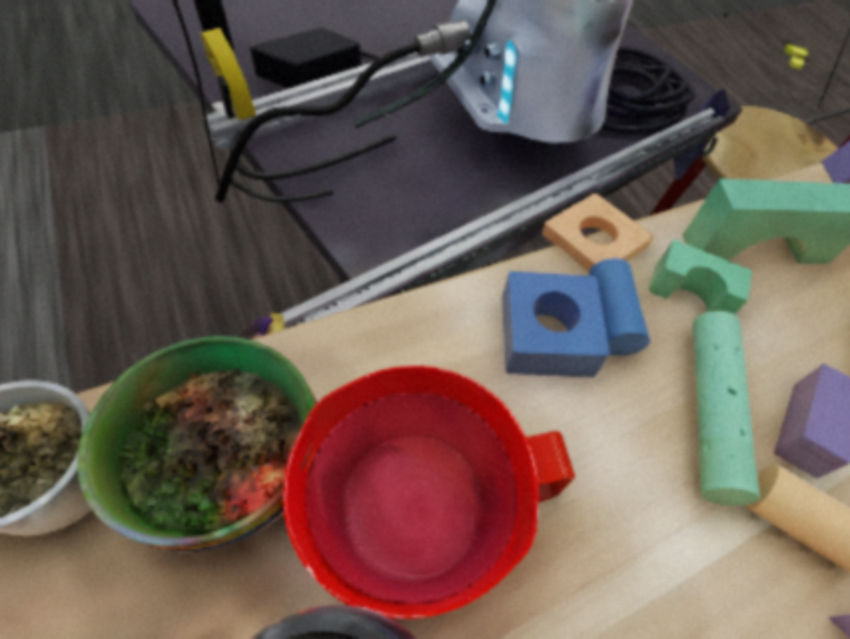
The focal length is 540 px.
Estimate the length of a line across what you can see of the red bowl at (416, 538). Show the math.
Real size ≈ 14.2 cm
Edge pixels: (303, 426), (520, 559)
Size in the image = √((520 - 303)² + (559 - 426)²) = 255 px
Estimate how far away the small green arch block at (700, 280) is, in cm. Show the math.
Real size ≈ 8.3 cm
Edge pixels: (656, 263), (747, 300)
Size in the image = √((747 - 656)² + (300 - 263)²) = 98 px
Distance from the camera = focal length · real size / size in the image = 540 · 8.3 / 98 = 45.7 cm
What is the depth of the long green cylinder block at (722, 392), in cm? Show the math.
Real size ≈ 15.3 cm
Edge pixels: (717, 311), (731, 505)
Size in the image = √((731 - 717)² + (505 - 311)²) = 195 px
Distance from the camera = focal length · real size / size in the image = 540 · 15.3 / 195 = 42.4 cm
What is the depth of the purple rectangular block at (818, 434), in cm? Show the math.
Real size ≈ 8.4 cm
Edge pixels: (807, 472), (838, 371)
Size in the image = √((838 - 807)² + (472 - 371)²) = 106 px
Distance from the camera = focal length · real size / size in the image = 540 · 8.4 / 106 = 42.8 cm
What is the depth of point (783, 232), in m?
0.498
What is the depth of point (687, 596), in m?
0.361
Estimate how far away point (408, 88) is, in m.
0.685
